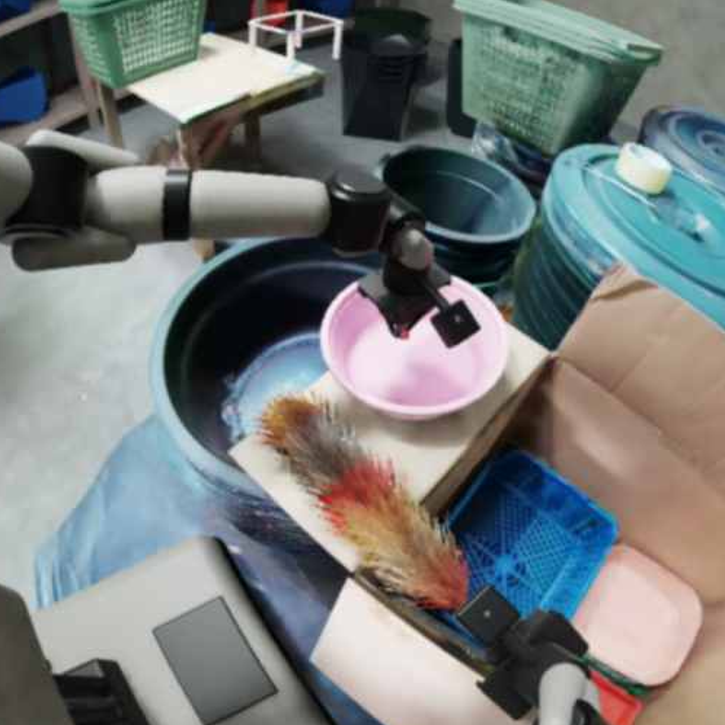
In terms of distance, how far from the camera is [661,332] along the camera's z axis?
538 mm

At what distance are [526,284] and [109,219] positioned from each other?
2.210ft

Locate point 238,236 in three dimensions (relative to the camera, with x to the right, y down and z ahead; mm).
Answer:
(-109, -109, 399)

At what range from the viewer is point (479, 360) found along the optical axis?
66.9cm

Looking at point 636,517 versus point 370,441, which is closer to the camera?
point 370,441

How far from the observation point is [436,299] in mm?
528

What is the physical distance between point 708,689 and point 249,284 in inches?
46.17

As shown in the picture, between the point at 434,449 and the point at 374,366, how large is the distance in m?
0.15

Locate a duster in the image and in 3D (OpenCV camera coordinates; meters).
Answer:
[399,545], at (0.038, 0.195, 0.486)

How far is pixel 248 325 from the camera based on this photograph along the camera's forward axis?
0.92m

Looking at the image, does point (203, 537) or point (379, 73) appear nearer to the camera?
point (203, 537)

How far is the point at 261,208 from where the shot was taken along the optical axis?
15.03 inches

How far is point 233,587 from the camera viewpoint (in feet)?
2.58

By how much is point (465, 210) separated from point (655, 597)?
102.6 cm

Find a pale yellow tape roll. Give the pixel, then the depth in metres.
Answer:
[631,162], 0.662 metres

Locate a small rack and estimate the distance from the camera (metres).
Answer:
(290,53), 1.203 metres

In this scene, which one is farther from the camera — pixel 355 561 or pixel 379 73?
pixel 379 73

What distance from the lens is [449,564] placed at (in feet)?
1.57

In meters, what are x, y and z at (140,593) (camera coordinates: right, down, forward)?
(-0.413, 0.416, 0.746)

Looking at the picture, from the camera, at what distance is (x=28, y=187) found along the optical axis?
0.901ft
